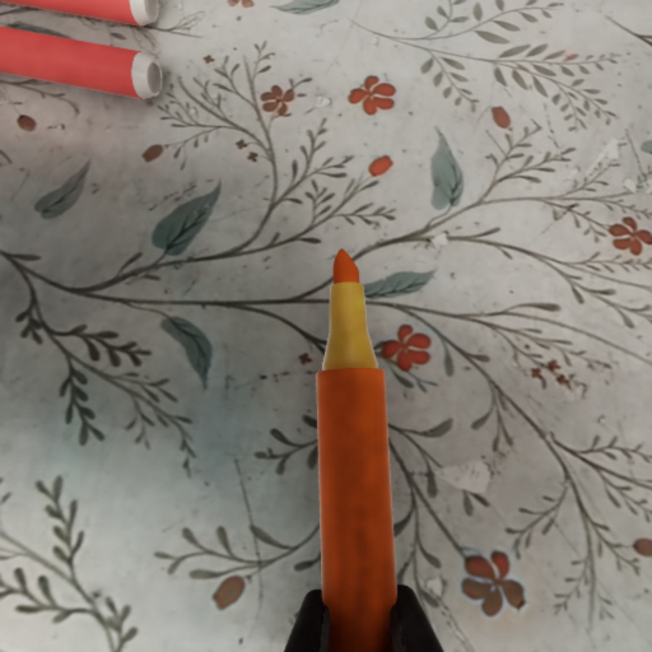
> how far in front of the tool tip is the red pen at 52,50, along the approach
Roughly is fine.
10cm.
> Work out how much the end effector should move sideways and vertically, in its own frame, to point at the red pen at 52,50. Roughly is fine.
Left 10cm, then up 13cm.
